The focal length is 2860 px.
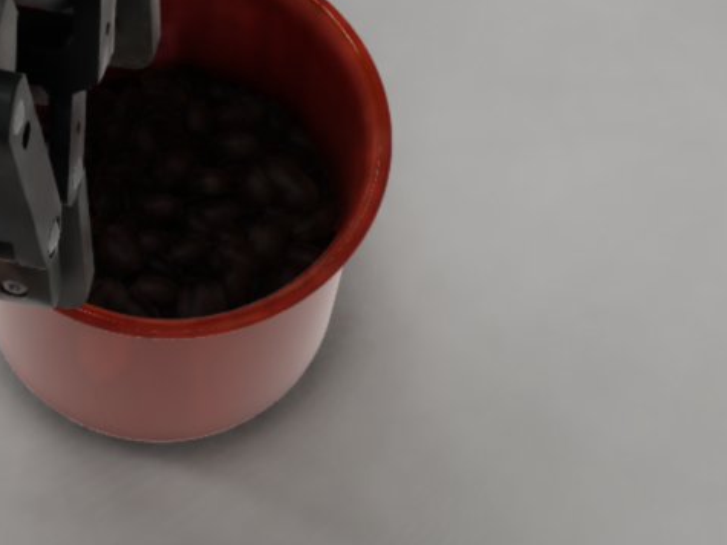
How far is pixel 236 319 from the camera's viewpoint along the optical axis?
0.570 m

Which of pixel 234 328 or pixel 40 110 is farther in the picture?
pixel 40 110

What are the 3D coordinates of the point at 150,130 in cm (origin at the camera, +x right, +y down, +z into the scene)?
(-4.7, -3.1, 63.3)

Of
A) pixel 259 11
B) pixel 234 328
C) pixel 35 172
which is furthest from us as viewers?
pixel 259 11

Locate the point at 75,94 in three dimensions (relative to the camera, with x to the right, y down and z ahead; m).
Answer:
(-0.048, -0.030, 0.476)

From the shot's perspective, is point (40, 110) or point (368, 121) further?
point (40, 110)

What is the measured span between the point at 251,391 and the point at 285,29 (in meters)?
0.079

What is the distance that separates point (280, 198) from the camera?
0.628m

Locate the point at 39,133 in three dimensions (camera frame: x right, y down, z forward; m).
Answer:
(-0.051, -0.022, 0.450)

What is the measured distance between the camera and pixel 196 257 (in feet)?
2.041

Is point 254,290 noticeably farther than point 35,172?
Yes

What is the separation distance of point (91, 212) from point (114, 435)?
5.1 centimetres

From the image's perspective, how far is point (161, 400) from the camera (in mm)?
614

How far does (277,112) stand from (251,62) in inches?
0.52

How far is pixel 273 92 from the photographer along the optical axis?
63.9 cm

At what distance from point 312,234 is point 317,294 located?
0.027m

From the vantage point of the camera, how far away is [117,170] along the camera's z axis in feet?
2.063

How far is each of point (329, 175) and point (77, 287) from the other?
0.126 meters

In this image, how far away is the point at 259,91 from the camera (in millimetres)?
642

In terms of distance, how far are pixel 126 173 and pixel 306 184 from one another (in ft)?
0.130

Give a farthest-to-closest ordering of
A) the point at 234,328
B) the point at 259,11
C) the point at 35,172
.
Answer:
1. the point at 259,11
2. the point at 234,328
3. the point at 35,172

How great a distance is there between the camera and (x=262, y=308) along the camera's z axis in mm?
571

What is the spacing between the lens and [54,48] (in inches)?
18.57
